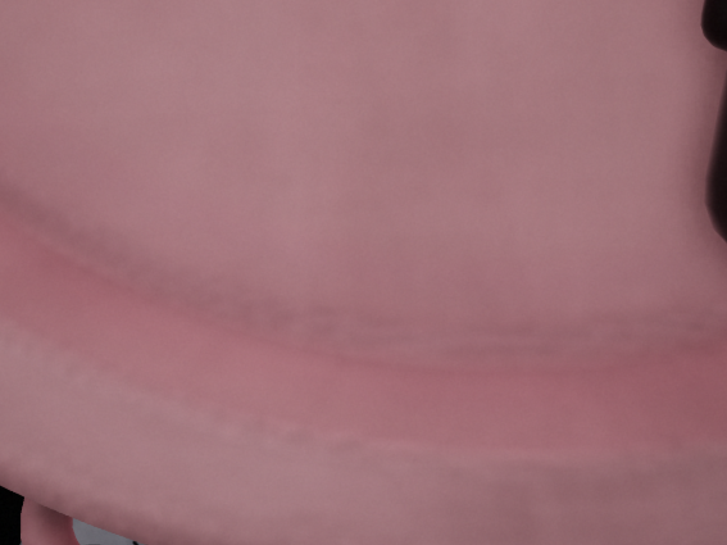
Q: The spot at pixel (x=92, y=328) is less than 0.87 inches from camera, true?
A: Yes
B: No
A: B: No
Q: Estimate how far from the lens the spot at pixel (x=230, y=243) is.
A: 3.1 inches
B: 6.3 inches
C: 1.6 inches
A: C: 1.6 inches
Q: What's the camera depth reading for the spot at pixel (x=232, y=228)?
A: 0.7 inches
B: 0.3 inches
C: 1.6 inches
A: C: 1.6 inches
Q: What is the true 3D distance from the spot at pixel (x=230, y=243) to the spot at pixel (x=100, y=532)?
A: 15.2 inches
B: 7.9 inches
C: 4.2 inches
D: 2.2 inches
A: B: 7.9 inches
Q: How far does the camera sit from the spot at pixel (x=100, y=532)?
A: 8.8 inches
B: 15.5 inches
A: A: 8.8 inches
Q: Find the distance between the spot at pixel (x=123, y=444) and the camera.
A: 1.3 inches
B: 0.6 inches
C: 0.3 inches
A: A: 1.3 inches
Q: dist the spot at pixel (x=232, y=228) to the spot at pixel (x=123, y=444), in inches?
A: 0.4 inches
